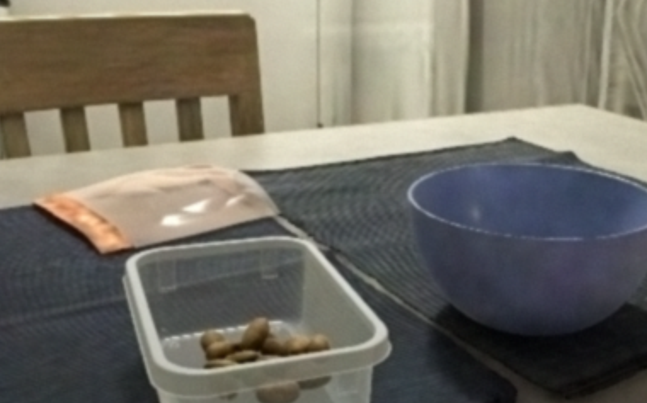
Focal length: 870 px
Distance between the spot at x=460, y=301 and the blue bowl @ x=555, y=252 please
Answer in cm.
roughly 7.0 cm
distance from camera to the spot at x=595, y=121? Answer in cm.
roughly 105.6 cm
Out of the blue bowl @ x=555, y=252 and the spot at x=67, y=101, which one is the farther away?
the spot at x=67, y=101
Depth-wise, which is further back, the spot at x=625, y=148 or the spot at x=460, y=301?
the spot at x=625, y=148
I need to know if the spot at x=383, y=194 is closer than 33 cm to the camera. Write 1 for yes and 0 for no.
0
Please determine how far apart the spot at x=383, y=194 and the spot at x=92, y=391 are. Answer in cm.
roughly 36.2 cm
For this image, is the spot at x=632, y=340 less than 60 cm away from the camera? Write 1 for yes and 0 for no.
1
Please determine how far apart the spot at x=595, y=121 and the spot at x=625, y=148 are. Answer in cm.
roughly 13.9 cm
